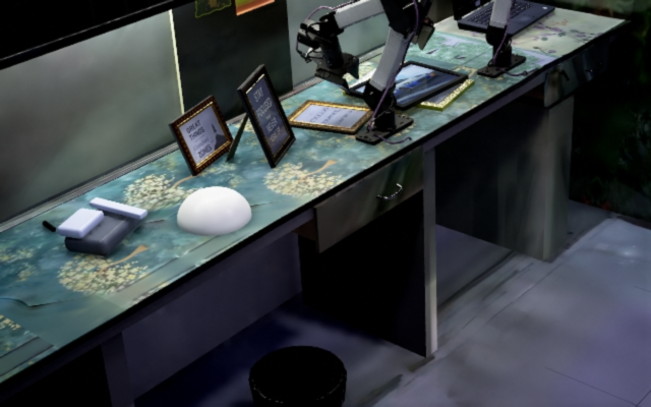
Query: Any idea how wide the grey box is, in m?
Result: 0.18 metres
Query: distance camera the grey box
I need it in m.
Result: 2.60 metres
